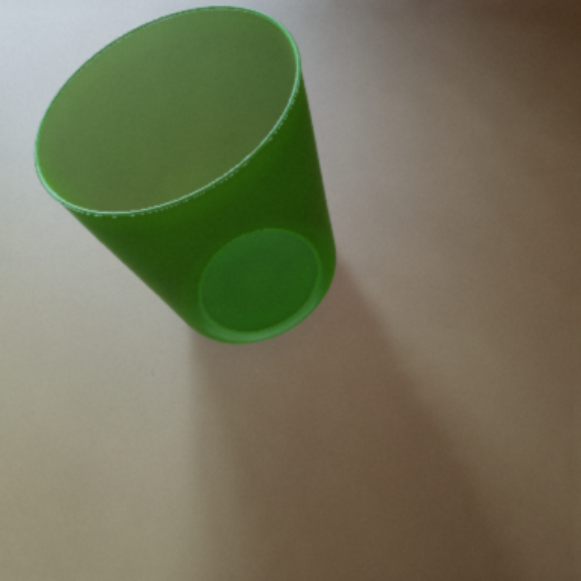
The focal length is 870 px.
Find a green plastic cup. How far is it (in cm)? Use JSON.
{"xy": [168, 147], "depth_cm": 28.6}
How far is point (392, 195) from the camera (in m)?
0.296
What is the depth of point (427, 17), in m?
0.341
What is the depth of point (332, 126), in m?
0.326
